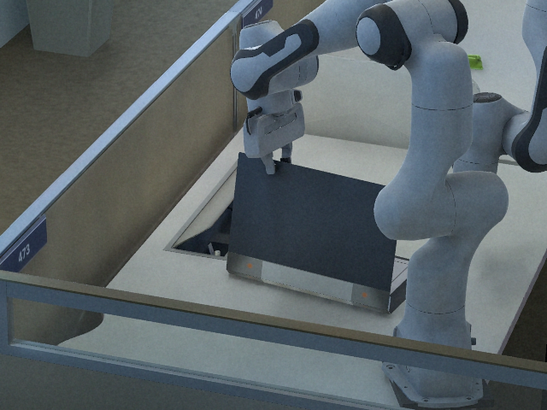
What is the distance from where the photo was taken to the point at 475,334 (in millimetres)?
4314

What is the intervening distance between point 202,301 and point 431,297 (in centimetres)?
56.4

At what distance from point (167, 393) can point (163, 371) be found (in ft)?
0.135

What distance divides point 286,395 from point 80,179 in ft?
2.469

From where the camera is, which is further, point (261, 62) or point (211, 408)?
point (261, 62)

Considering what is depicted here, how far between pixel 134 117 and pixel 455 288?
0.878m

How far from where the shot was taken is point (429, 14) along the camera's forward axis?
3.947m

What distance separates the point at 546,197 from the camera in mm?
4905

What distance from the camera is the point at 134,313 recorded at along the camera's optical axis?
382.9 centimetres

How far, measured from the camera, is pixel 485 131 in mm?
4404

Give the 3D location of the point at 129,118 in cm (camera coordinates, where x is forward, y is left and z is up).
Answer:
(456.8, 29.6, 17.8)

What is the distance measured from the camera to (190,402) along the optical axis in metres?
3.873

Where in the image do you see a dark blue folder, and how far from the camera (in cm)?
(330, 245), 438.9 cm

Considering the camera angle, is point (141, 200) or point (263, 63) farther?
point (141, 200)

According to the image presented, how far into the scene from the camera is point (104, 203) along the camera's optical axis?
446.6 cm

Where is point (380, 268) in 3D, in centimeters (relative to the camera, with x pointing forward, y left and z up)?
(435.0, -21.0, -12.5)

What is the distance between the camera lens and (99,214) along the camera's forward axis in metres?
4.446

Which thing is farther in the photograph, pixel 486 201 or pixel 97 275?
pixel 97 275
